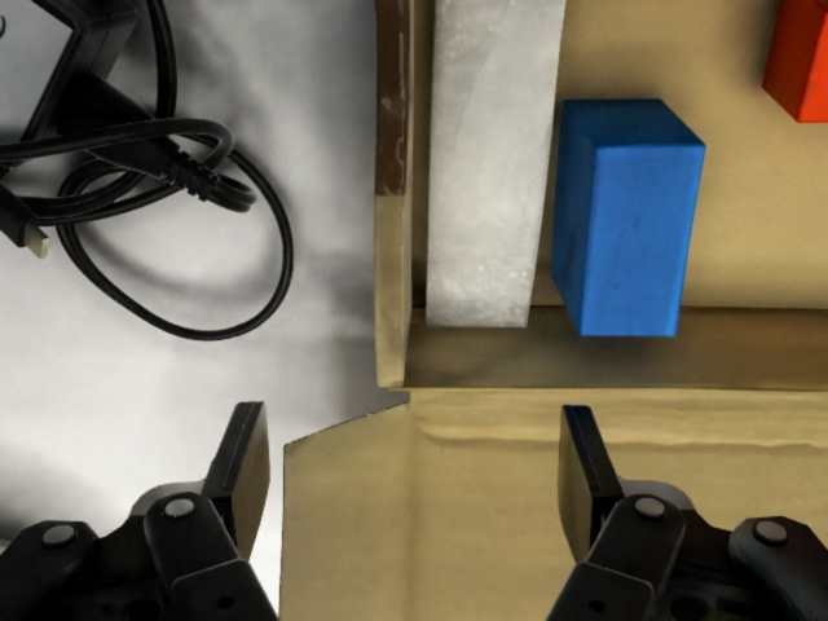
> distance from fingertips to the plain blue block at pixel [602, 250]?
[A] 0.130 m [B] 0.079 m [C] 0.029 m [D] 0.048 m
[B]
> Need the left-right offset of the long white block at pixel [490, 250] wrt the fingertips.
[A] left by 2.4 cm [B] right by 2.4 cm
[B]
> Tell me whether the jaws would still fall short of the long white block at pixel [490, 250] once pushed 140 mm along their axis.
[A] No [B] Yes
[A]
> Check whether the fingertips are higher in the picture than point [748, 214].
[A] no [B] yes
[A]
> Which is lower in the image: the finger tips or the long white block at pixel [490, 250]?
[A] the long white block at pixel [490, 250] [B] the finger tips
[B]
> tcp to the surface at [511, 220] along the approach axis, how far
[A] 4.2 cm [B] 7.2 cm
[B]
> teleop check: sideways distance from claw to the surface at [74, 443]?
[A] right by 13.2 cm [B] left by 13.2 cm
[B]
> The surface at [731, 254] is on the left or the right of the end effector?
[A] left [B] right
[B]
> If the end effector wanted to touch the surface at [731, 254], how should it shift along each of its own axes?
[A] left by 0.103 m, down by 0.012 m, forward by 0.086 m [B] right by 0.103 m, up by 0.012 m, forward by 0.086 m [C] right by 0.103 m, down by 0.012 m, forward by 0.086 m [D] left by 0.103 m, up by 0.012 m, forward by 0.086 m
[B]
